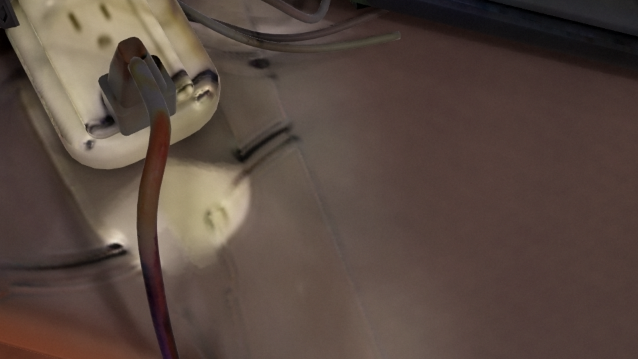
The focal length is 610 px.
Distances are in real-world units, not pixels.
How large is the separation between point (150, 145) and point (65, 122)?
0.270ft

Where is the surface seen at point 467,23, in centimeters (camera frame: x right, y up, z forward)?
(7.4, 7.8, 30.7)

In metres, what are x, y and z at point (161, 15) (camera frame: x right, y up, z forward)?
(-0.068, 0.071, 0.266)

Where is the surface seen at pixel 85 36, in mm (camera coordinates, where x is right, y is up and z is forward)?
(-95, 58, 251)

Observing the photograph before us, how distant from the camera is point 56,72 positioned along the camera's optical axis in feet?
0.809

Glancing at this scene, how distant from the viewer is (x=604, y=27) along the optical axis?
30.8 cm

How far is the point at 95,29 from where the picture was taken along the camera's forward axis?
253 mm

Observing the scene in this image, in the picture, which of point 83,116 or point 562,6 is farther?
point 562,6

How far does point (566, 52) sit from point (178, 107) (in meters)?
0.202

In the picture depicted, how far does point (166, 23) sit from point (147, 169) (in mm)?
107

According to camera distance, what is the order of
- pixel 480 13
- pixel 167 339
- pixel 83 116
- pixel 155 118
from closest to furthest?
1. pixel 155 118
2. pixel 167 339
3. pixel 83 116
4. pixel 480 13

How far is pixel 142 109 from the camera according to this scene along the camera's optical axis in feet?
0.758

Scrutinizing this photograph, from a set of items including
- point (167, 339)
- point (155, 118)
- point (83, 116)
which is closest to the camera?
point (155, 118)

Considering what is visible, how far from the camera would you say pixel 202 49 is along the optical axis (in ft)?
0.880

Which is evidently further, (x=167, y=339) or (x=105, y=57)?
(x=105, y=57)

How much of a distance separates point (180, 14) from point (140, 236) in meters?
0.123

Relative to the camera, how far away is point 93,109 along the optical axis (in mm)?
243

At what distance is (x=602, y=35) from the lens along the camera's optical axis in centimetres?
31.4

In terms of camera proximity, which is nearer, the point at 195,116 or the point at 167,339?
the point at 167,339

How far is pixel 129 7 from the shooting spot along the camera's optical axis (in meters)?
0.259

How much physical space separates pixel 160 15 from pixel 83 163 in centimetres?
7.1

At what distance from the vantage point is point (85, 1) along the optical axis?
25.6 centimetres
